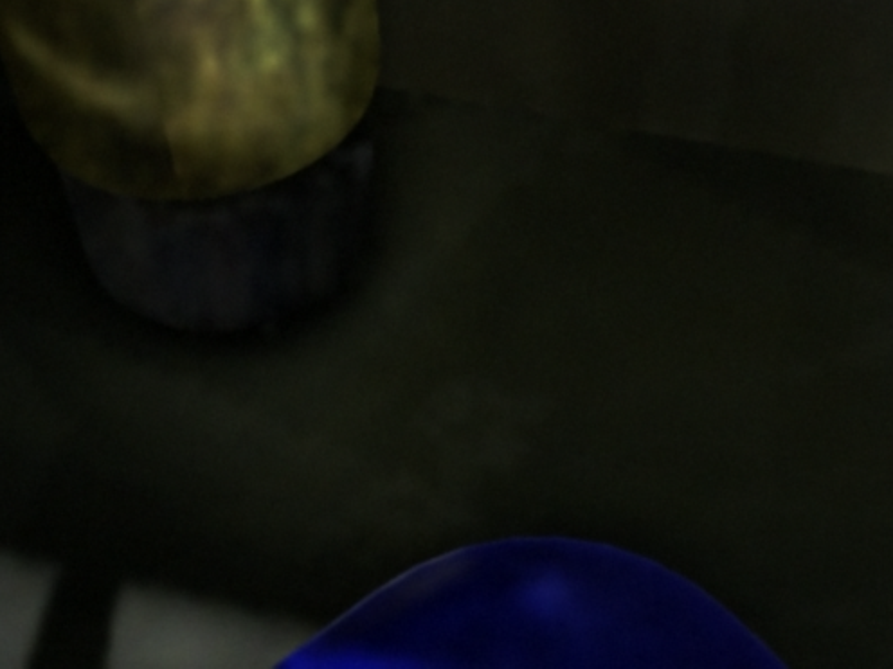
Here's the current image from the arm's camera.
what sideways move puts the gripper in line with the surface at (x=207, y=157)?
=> Left: 4 cm.
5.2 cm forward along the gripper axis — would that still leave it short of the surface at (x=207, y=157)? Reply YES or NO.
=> NO.
